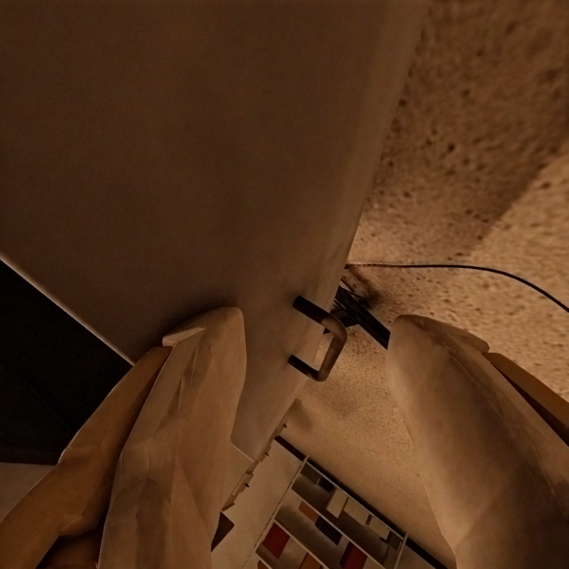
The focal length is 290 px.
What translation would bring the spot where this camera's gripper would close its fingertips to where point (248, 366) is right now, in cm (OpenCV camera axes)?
(-2.6, 2.3, 5.0)

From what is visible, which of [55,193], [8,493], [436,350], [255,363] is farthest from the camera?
[8,493]

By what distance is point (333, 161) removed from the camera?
0.098 metres

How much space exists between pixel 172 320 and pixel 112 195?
0.109 feet

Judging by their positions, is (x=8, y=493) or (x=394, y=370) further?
(x=8, y=493)

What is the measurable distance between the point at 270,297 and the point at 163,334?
0.174 feet

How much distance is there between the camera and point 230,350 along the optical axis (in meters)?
0.069

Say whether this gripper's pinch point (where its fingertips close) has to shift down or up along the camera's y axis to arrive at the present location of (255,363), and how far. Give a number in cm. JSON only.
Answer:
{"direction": "down", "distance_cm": 2.4}

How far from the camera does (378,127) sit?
0.121 metres

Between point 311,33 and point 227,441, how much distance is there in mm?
87

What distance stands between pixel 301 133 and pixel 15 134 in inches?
2.28

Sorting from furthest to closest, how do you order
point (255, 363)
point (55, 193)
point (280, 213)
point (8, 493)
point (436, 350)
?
point (8, 493), point (255, 363), point (280, 213), point (436, 350), point (55, 193)

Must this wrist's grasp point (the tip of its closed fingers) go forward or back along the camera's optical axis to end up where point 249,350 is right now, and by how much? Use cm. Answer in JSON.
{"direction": "forward", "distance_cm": 3.8}

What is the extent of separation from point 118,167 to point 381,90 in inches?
3.97

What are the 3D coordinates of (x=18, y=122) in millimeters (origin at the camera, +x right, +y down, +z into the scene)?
(-25, -15, 28)

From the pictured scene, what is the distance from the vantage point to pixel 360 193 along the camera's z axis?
0.494ft

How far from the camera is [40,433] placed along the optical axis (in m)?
0.312

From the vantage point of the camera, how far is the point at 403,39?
0.096 m

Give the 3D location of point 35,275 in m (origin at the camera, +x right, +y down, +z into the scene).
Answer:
(-0.030, -0.001, 0.036)

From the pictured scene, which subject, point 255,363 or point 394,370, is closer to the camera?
point 394,370

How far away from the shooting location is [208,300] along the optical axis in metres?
0.075

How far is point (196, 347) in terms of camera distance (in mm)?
55

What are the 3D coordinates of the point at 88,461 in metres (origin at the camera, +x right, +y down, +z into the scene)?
(-0.026, 0.023, 0.039)

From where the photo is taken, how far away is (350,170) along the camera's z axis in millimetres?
118

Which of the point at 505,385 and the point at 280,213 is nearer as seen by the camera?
the point at 505,385

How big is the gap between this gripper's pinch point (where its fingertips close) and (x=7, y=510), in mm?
309
